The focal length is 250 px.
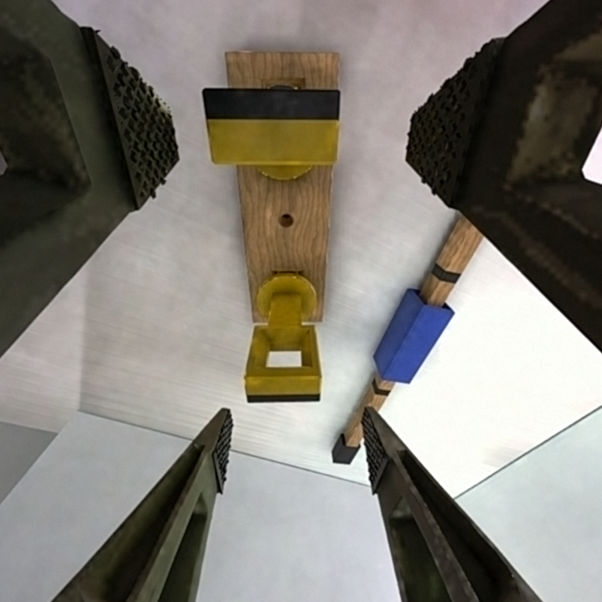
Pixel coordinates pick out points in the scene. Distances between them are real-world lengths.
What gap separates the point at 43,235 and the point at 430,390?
0.378 m

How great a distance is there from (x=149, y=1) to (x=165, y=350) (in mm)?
282

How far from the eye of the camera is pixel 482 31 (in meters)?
0.133

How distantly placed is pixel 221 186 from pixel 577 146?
19.3 cm

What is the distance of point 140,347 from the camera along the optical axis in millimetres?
275

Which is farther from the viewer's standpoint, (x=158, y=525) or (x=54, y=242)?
(x=158, y=525)

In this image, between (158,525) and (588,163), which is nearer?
(158,525)

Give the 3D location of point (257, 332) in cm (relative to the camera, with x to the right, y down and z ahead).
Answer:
(-2.5, 1.5, 14.2)

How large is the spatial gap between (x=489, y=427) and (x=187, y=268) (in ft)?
1.497

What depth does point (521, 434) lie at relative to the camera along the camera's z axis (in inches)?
15.65

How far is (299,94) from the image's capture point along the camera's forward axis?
56 mm

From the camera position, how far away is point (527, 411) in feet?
1.196

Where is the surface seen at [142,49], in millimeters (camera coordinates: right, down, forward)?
(-99, -159, 132)

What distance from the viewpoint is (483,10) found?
0.127 metres

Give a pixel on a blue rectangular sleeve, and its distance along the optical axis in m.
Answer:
(401, 345), 0.239 m

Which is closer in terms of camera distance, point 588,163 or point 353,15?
point 353,15

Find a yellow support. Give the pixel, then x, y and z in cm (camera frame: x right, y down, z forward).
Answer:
(266, 383), at (-1.7, 3.5, 11.9)

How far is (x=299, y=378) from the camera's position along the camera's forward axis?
0.118 meters

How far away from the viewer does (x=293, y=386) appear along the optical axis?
0.121m
